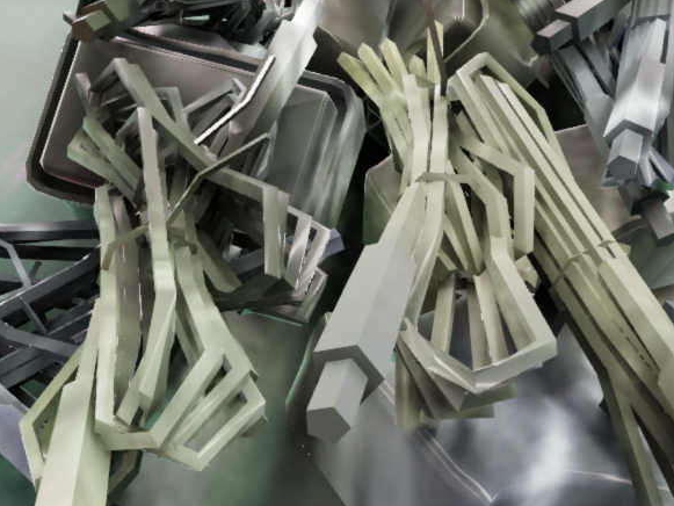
Measured in 3D, the distance from the tangled cable at column 635, row 146 to the point at column 541, row 173 is 21 mm.
The estimated depth of the tangled cable at column 635, row 146 from the camera is 165 mm.
Comparing the point at column 185, row 269 and the point at column 189, row 156, the smaller distance from the camera belongs to the point at column 185, row 269.
The actual distance between the point at column 446, row 159 and the point at column 347, row 331 is close to 59 mm.
